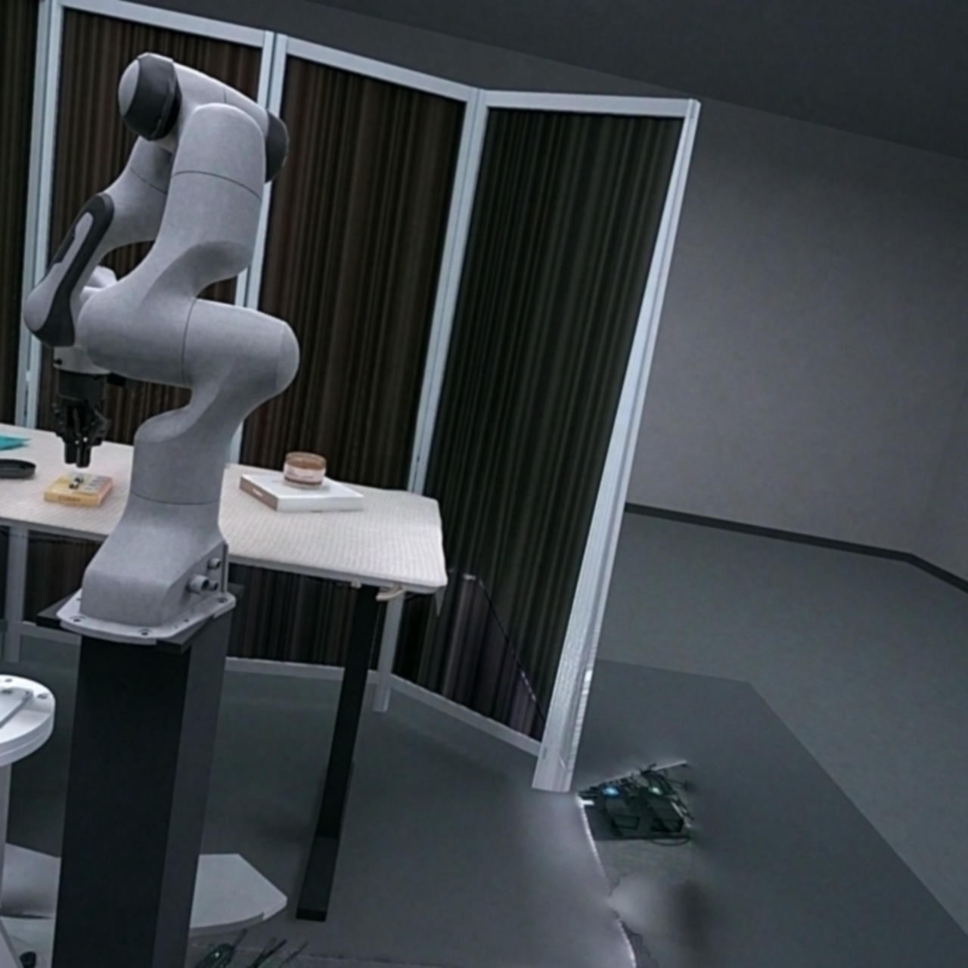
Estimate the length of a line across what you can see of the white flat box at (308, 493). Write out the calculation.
True span: about 22.9 cm
Endpoints: (247, 493), (358, 493)
Span in pixels = 358 - 247 = 111 px
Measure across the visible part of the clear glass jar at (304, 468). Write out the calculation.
True span: about 8.5 cm
Endpoints: (284, 465), (325, 471)
Span in pixels = sqrt((325 - 284)^2 + (471 - 465)^2) = 41 px
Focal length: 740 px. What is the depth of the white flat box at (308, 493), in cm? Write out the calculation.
Distance = focal length * true span / span in pixels = 740 * 22.9 / 111 = 152.7 cm
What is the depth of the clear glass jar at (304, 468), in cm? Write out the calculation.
Distance = focal length * true span / span in pixels = 740 * 8.5 / 41 = 153.4 cm
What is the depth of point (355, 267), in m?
1.94
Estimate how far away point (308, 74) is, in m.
1.82
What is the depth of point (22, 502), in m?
1.24
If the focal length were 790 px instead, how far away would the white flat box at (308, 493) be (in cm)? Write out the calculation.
Distance = focal length * true span / span in pixels = 790 * 22.9 / 111 = 163.0 cm
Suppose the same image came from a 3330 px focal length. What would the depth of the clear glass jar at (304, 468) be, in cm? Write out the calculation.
Distance = focal length * true span / span in pixels = 3330 * 8.5 / 41 = 690.4 cm
